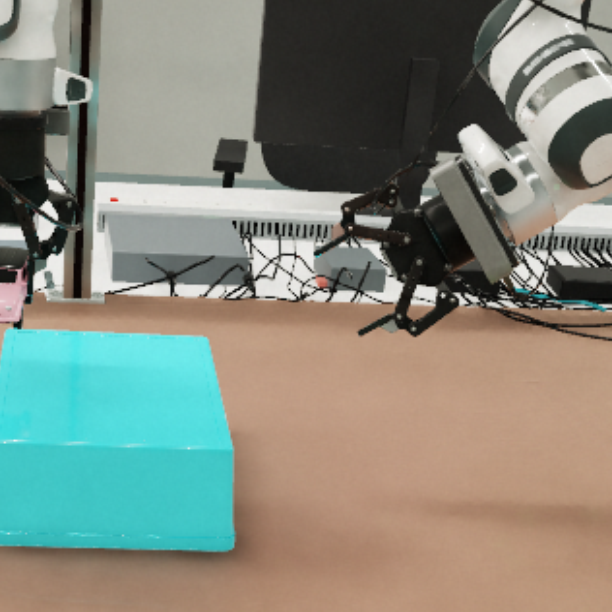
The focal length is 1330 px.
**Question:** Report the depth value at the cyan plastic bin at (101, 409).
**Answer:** 1.28 m.

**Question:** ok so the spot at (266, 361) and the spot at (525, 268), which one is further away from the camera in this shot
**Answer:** The spot at (525, 268).

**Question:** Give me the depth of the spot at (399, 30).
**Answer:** 2.48 m.

